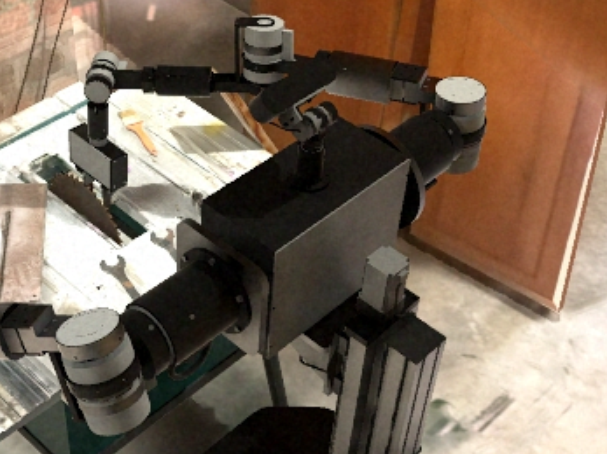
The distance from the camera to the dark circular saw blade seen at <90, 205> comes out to 2.29 metres.
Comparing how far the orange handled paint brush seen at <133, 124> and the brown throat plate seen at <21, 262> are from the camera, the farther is the orange handled paint brush.
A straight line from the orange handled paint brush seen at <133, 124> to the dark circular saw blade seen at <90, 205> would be 0.31 metres long.
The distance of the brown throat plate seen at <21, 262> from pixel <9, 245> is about 0.06 metres.
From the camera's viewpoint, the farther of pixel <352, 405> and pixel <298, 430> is pixel <298, 430>.
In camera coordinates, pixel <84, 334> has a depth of 1.53 metres.
